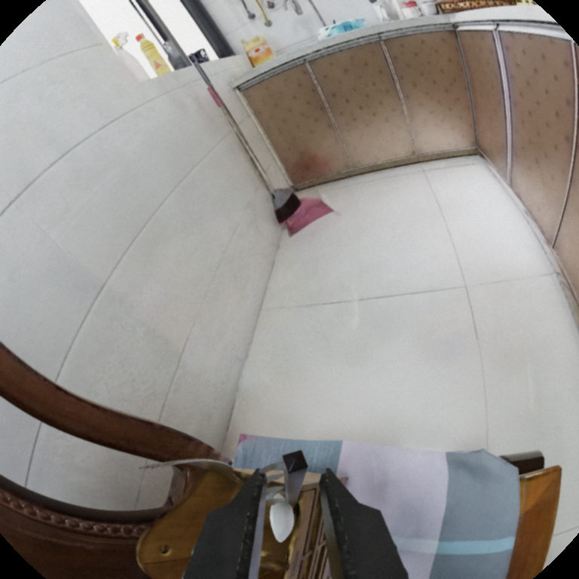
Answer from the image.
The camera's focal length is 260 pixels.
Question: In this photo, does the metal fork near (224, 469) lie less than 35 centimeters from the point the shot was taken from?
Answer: Yes.

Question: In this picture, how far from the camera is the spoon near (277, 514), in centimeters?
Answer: Maybe 11.3 centimeters.

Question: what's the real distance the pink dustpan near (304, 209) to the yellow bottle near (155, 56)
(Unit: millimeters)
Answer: They're about 1091 millimeters apart.

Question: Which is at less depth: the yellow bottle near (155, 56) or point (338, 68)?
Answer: The yellow bottle near (155, 56) is nearer the lens.

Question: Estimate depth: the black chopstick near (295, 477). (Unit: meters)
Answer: Around 0.076 meters.

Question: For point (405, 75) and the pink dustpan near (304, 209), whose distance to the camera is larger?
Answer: The more distant is the pink dustpan near (304, 209).

